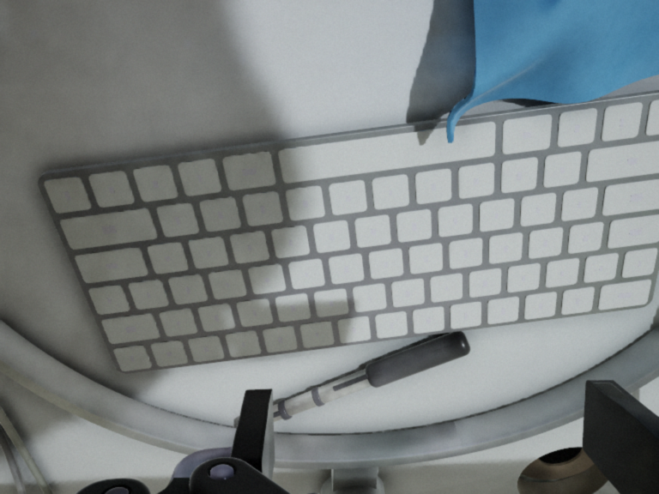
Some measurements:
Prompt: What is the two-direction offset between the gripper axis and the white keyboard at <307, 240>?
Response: left: 34 mm, up: 32 mm

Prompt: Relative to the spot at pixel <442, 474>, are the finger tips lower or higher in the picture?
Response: higher

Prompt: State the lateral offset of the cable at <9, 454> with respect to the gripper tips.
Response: left: 208 mm

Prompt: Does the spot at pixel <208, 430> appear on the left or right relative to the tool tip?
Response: left

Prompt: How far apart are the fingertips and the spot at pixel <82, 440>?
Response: 248 mm

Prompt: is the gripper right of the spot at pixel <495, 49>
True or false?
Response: false

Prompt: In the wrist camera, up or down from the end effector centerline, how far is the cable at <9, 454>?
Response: down: 101 mm

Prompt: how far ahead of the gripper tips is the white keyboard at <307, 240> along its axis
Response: 98 mm

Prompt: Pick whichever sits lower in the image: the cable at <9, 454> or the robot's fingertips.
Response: the cable at <9, 454>

